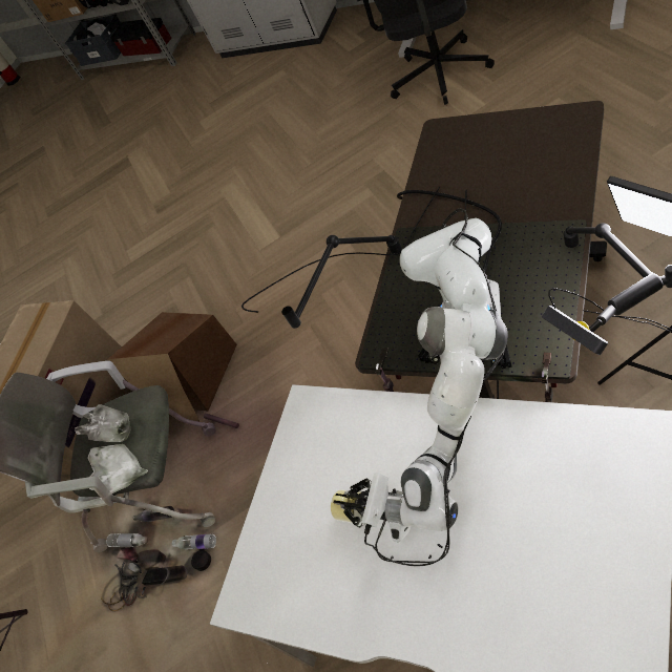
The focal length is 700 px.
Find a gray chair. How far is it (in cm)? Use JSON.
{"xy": [35, 410], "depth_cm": 287.9}
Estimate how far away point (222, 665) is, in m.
2.703
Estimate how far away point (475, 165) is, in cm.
263.4
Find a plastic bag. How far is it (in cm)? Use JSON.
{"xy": [120, 462], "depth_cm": 285.7}
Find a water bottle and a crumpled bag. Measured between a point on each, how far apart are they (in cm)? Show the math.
Water bottle: pixel (204, 543), depth: about 297.7 cm
Crumpled bag: pixel (116, 424), depth: about 290.9 cm
Gap across the image: about 62.0 cm
Depth gap = 297.7 - 290.9 = 6.8 cm
Total distance = sqrt(gap across the image^2 + depth gap^2) = sqrt(62.0^2 + 6.8^2) = 62.4 cm
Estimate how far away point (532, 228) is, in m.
2.351
